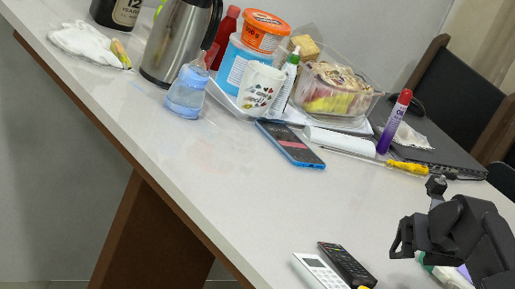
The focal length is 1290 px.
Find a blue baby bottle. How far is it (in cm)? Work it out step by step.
Position in the image: (178, 92)
Edge pixels: (168, 91), (201, 105)
Size in the image = sqrt((201 - 168)^2 + (105 - 91)^2) = 36 px
Real size: about 7.0 cm
Distance from the camera = focal length * real size / size in the image = 1290 * 7.0 / 36 = 250.8 cm
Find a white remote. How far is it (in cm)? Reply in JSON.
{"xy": [329, 282], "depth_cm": 204.3}
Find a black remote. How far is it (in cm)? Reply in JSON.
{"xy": [367, 279], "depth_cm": 210.2}
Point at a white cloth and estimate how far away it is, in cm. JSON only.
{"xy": [96, 52], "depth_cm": 257.8}
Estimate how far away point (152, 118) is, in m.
2.439
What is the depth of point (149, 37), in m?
2.600
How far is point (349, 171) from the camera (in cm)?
259.4
